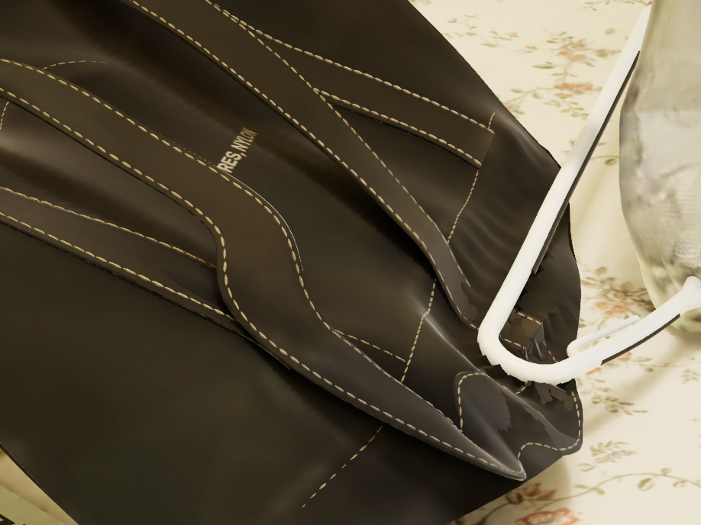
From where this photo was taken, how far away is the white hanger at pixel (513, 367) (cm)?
77.0 cm

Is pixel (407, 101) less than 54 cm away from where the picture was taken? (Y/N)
N

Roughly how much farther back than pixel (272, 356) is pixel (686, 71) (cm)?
16.5 cm

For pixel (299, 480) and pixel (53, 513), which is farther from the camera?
pixel (53, 513)

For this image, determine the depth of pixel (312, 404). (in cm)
68.0 cm

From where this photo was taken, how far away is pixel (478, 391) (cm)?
72.9 cm

